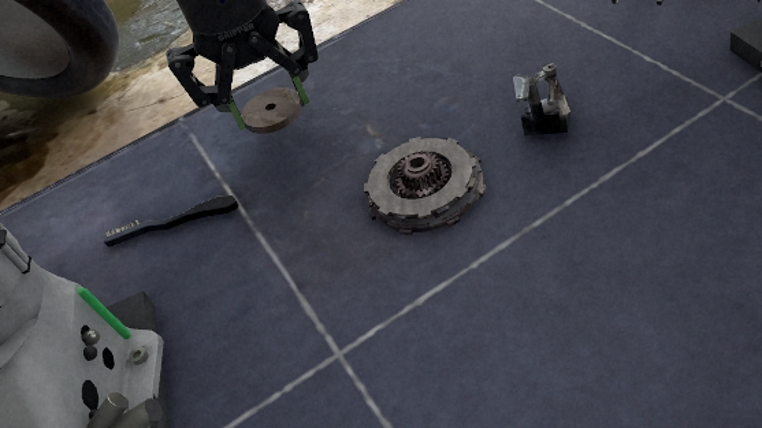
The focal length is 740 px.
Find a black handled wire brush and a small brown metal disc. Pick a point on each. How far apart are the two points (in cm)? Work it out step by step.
Black handled wire brush: pixel (214, 208), depth: about 71.9 cm
Small brown metal disc: pixel (278, 110), depth: about 76.5 cm
Gap across the image: about 11.2 cm
Depth gap = 76.5 - 71.9 = 4.6 cm
Straight-line distance = sqrt(gap across the image^2 + depth gap^2) = sqrt(11.2^2 + 4.6^2) = 12.1 cm
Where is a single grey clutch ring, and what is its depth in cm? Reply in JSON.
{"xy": [458, 207], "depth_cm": 65.3}
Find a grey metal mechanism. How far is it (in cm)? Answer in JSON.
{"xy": [556, 104], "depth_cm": 69.9}
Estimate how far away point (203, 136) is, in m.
0.828
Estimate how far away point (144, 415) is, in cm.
49.3
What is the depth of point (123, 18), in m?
1.479
